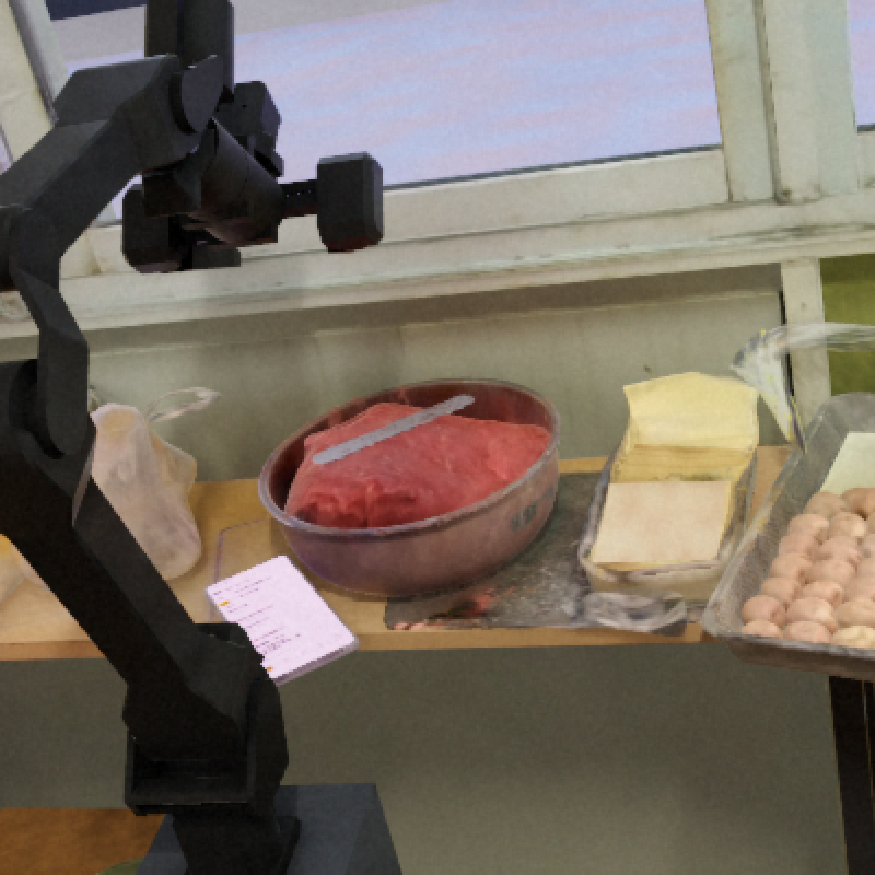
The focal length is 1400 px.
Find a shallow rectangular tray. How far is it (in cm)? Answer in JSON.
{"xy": [729, 600], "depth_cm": 95.6}
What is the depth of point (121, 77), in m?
0.784
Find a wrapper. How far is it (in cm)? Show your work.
Location: (685, 532)
Edge pixels: (601, 523), (723, 520)
Size in the image = sqrt((723 - 601)^2 + (523 - 520)^2) = 122 px
Actual size ≈ 9.0 cm
Depth = focal length * actual size / size in the image = 1400 * 9.0 / 122 = 103.3 cm
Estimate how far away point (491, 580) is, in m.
1.082
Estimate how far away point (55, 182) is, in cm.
68.5
